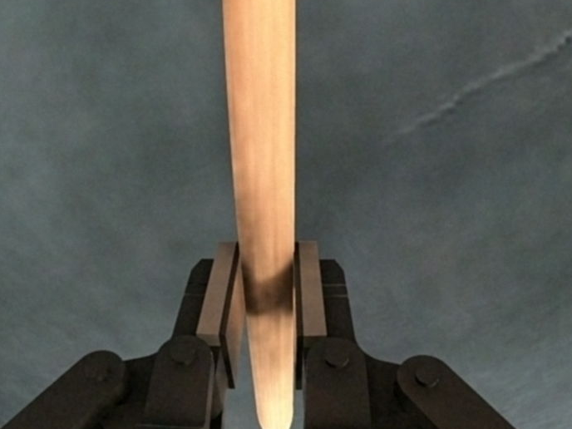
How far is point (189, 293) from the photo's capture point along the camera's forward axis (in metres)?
0.10

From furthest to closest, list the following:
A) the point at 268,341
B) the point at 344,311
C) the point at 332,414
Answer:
the point at 268,341 > the point at 344,311 > the point at 332,414

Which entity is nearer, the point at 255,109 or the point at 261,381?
the point at 255,109

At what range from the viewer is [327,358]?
79mm

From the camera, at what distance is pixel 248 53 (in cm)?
7.7

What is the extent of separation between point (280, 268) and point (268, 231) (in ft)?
0.04

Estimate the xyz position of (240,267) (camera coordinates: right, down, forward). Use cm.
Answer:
(-1.2, 1.5, 11.3)

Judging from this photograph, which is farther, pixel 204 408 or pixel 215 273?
pixel 215 273

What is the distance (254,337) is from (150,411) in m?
0.06

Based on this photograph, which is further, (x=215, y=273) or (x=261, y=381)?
(x=261, y=381)

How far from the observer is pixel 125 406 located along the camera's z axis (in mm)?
76

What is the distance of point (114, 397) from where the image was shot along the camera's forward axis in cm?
7.4

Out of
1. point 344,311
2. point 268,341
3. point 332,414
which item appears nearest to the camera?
point 332,414

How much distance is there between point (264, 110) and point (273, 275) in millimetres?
45

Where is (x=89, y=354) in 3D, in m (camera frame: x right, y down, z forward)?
(-0.043, 0.030, 0.080)

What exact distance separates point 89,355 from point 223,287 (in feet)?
0.12

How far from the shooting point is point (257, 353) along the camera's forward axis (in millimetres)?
129

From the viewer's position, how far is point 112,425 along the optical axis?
0.08m

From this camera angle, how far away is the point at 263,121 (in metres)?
0.09

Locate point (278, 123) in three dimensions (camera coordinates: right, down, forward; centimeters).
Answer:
(-0.2, -1.9, 8.6)

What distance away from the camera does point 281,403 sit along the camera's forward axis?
5.71 inches
